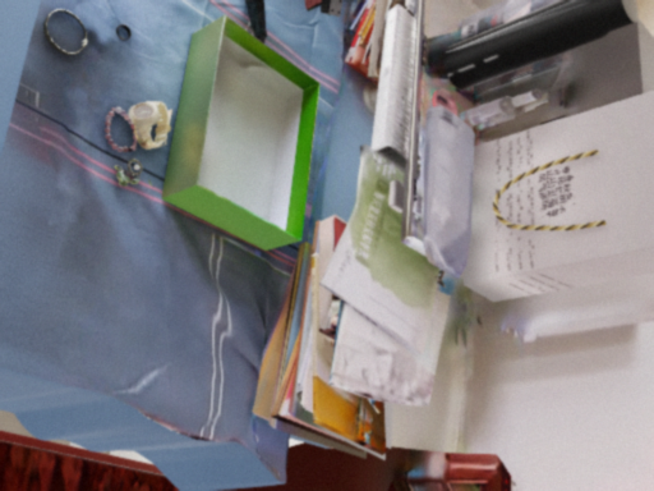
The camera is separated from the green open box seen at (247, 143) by 4.3 ft.
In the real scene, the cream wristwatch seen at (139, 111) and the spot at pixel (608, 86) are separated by 2.1 ft, point to point.
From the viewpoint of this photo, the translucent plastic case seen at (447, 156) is 4.0 ft away.
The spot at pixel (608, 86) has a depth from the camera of 3.9 ft.
